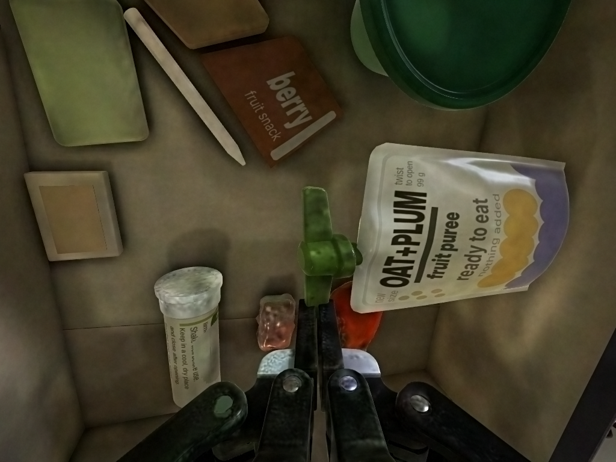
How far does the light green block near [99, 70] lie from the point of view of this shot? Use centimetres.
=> 12.3
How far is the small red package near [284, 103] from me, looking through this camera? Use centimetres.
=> 15.1
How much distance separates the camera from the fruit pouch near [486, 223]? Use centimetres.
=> 11.0
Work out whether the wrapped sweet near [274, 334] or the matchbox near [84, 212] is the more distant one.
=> wrapped sweet
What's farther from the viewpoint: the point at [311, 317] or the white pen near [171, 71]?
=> white pen near [171, 71]
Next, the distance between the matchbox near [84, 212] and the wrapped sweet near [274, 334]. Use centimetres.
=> 12.2
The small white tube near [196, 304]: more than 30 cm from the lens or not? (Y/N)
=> N.
